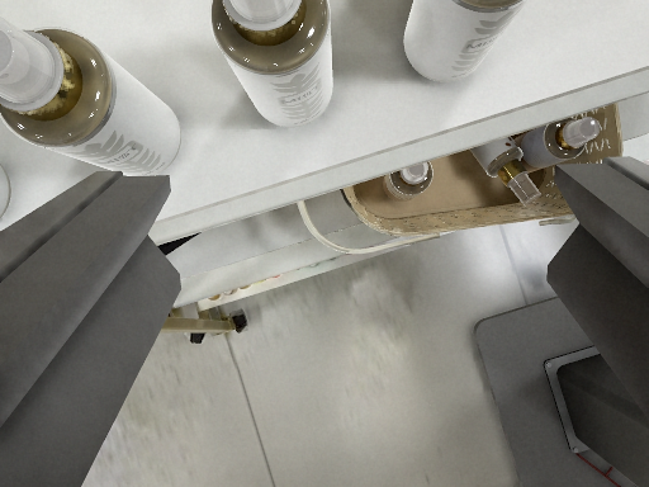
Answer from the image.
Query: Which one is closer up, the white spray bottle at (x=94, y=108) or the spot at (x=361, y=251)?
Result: I'd say the white spray bottle at (x=94, y=108).
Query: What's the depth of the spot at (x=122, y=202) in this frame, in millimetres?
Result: It's roughly 97 millimetres from the lens.
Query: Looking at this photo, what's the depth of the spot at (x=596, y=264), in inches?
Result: Around 4.0 inches.
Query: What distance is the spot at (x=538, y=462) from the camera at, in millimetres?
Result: The camera is 1454 millimetres from the spot at (x=538, y=462).
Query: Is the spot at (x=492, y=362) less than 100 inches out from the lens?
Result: yes
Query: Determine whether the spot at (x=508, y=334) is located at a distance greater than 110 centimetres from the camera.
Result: yes
